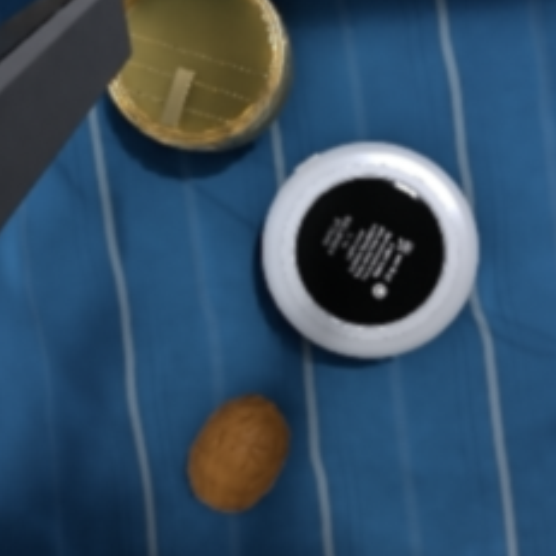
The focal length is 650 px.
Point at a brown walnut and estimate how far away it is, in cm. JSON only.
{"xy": [251, 458], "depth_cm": 22.3}
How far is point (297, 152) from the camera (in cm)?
25.1
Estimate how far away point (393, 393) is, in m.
0.249
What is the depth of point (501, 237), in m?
0.246
